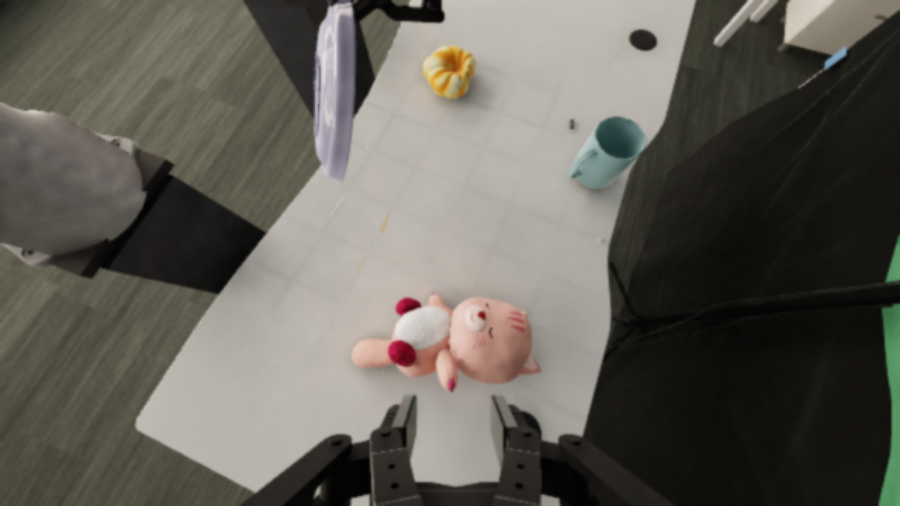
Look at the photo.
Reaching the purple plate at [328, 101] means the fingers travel 119 millimetres left, 241 millimetres up and 118 millimetres forward.
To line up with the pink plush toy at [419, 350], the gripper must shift left.
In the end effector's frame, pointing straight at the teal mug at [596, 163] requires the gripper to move up.
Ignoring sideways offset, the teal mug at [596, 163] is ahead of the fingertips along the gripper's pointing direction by 300 millimetres.
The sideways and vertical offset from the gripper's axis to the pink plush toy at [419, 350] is 40 millimetres left and 24 millimetres down.
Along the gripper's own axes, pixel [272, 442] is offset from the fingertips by 250 millimetres left, 162 millimetres down and 268 millimetres forward.
